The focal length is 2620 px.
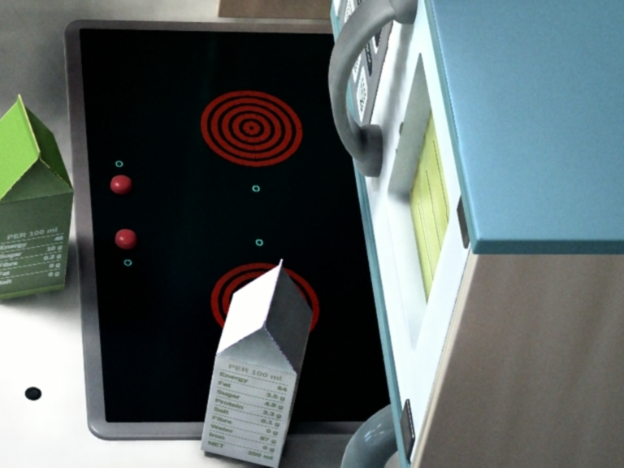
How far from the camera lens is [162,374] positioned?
1.24 m

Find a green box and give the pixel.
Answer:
(36, 251)

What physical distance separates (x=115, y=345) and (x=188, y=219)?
3.55 inches

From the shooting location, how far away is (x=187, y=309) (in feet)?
4.16

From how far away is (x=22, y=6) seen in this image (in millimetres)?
1393

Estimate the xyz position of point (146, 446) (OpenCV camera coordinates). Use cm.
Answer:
(-7.7, 9.9, 121.3)

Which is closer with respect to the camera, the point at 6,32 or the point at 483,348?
the point at 483,348

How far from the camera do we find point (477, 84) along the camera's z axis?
0.84 meters

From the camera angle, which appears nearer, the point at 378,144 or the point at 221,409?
the point at 378,144

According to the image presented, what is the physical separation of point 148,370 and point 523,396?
0.40 m

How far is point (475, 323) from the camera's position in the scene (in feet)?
2.73

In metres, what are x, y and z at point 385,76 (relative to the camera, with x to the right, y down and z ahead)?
(0.027, -0.057, 0.955)

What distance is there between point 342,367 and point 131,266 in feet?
0.38

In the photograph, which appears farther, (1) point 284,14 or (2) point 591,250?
(1) point 284,14

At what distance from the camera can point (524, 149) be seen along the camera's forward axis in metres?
0.82

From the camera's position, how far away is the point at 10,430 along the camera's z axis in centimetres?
120.9

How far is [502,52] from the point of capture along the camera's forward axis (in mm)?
850

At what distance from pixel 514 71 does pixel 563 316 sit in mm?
81

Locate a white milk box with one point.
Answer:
[249, 368]
